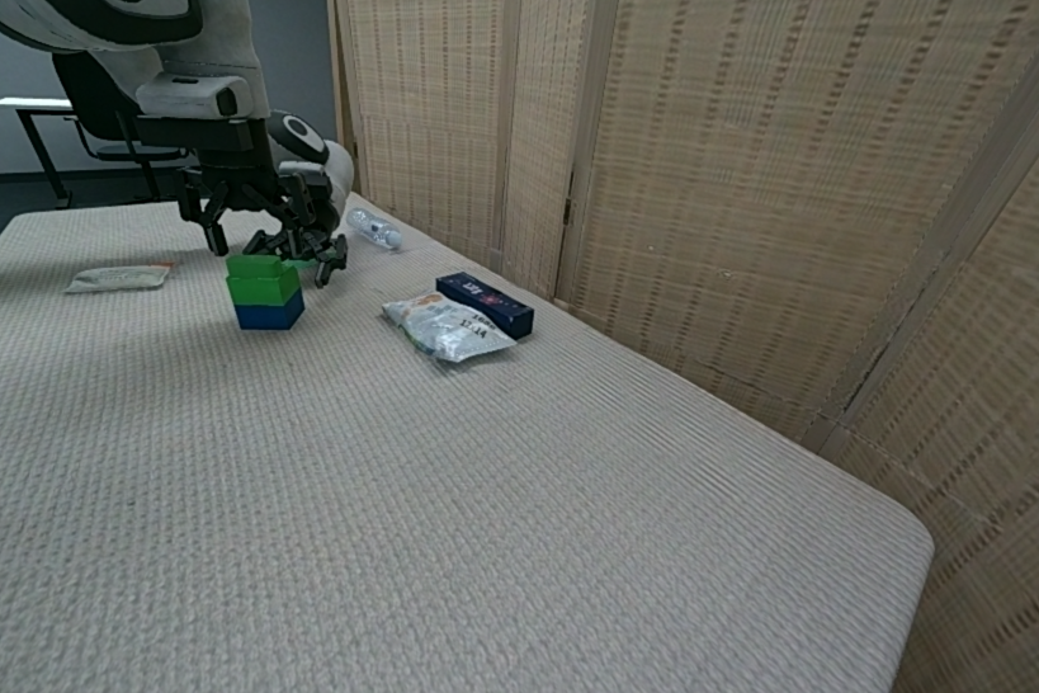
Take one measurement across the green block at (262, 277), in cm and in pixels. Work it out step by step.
Real size ≈ 6.3 cm
Edge pixels: (262, 255), (262, 304)
Size in the image = 304 − 255 = 49 px
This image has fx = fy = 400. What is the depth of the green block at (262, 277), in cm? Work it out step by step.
Depth = focal length × real size / size in the image = 400 × 6.3 / 49 = 51.4 cm
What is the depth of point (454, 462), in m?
0.37
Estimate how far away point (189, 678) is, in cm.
22.5
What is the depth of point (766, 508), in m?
0.35
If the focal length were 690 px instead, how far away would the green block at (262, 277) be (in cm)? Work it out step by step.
Depth = focal length × real size / size in the image = 690 × 6.3 / 49 = 88.7 cm
